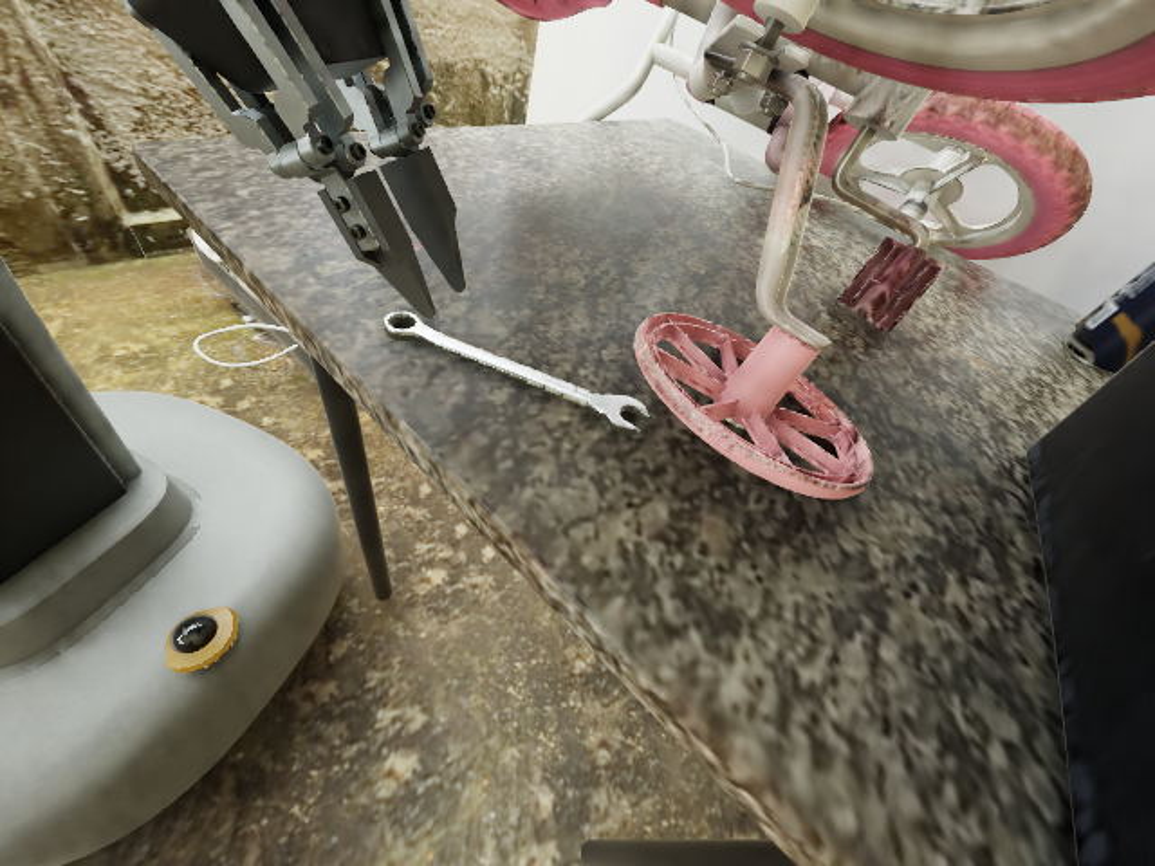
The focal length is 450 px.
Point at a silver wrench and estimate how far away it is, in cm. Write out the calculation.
Pixel: (417, 332)
Opposite edges: (386, 316), (620, 412)
Span in the image = √((620 - 386)² + (412 - 316)²) = 253 px
Physical span ≈ 13.1 cm
Distance = focal length · physical span / span in the image = 450 · 13.1 / 253 = 23.3 cm
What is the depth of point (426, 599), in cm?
86.1
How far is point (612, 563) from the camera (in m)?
0.173
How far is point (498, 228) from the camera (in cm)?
33.4
